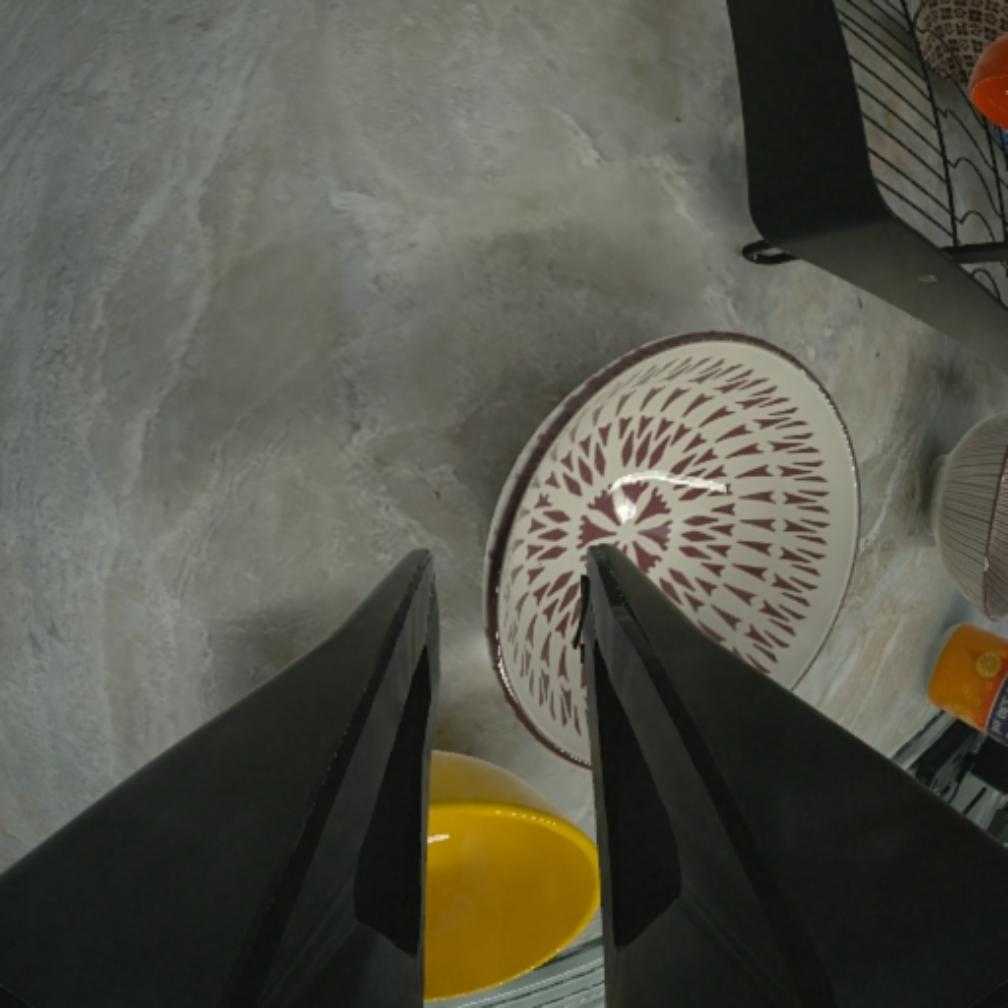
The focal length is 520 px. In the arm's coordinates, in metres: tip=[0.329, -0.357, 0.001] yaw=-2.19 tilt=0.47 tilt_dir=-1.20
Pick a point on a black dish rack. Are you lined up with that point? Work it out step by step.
Black dish rack: at (806, 54)
Spot straight below the gripper: (492, 560)
Offset right in the image ≈ 0.097 m
Offset up in the image ≈ 0.144 m
Image right, in the arm's axes = (cos(yaw), sin(yaw)) = (cos(-2.19), sin(-2.19)) = (-0.580, -0.814)
Image up, in the arm's axes = (-sin(yaw), cos(yaw)) = (0.814, -0.580)
Move = offset right * image right + offset up * image up = 0.097 * (-0.580, -0.814) + 0.144 * (0.814, -0.580) = (0.061, -0.162) m
Target = tip + move = (0.329, -0.357) + (0.061, -0.162) = (0.390, -0.519) m
Distance to move = sqrt(0.061^2 + (-0.162)^2) = 0.173 m
Lined up (within 0.02 m)? 0.173 >= 0.02, so no
